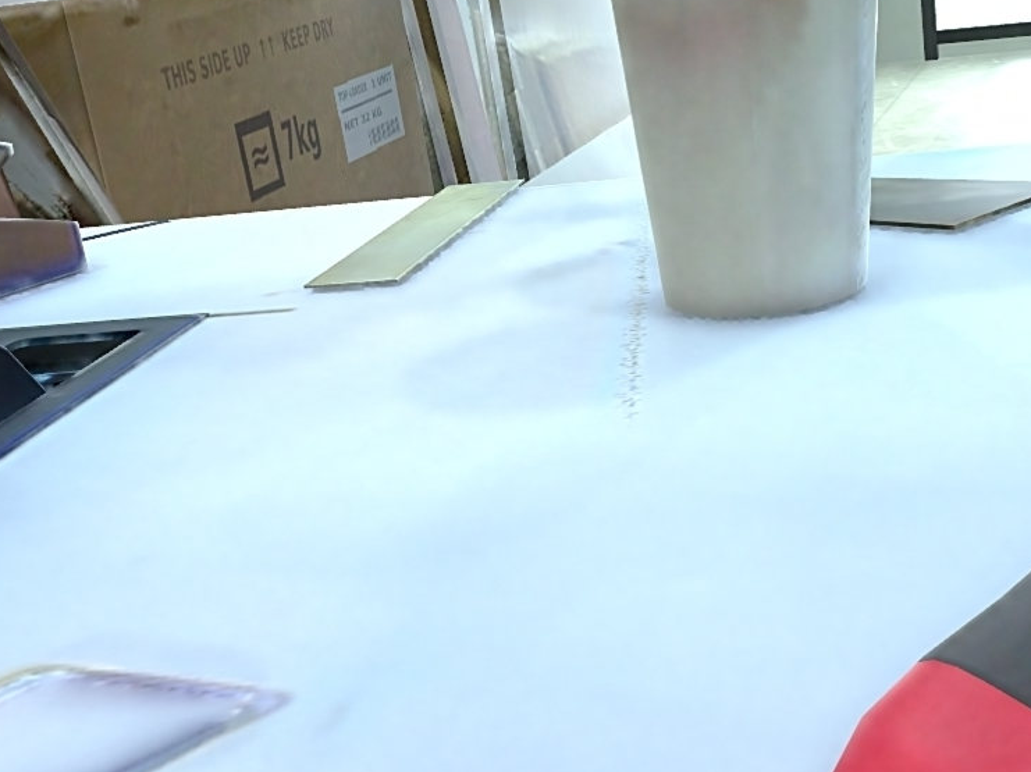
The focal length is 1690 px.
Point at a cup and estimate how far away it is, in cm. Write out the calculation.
Pixel: (771, 207)
Opposite edges: (627, 94), (875, 60)
Size in pixels = √((875 − 627)² + (94 − 60)²) = 250 px
Actual size ≈ 6.4 cm
Distance = focal length × actual size / size in pixels = 1690 × 6.4 / 250 = 43.3 cm
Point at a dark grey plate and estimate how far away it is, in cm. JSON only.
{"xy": [927, 207], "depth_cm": 52.5}
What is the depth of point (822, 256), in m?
0.44
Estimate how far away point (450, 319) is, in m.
0.48
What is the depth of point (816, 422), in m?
0.36
